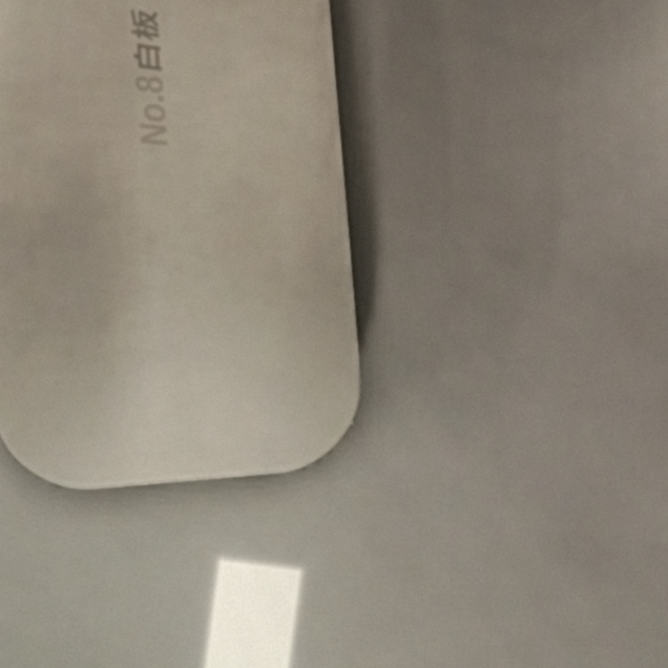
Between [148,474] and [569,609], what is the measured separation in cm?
8.2

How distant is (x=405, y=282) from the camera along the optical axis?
0.742 ft

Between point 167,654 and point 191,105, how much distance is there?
0.100 meters

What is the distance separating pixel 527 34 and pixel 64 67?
0.085m

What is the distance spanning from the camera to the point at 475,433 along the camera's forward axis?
226mm

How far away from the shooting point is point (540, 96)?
22.5 cm

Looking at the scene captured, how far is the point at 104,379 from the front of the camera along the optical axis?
0.200 meters

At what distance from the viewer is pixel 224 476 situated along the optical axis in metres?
0.204

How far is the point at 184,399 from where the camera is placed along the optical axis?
200mm

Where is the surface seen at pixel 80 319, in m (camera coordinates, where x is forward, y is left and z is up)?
(0.198, 0.040, 0.002)

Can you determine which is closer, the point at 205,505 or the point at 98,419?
the point at 98,419

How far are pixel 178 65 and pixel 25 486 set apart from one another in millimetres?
84

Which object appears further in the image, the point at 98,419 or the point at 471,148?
the point at 471,148

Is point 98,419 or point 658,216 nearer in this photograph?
point 98,419

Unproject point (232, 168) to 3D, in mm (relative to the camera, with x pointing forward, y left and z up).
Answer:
(195, 16, 26)

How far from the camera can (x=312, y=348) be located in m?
0.199

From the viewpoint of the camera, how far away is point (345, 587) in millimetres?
227

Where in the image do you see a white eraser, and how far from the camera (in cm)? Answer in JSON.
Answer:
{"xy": [105, 286], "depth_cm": 19.7}
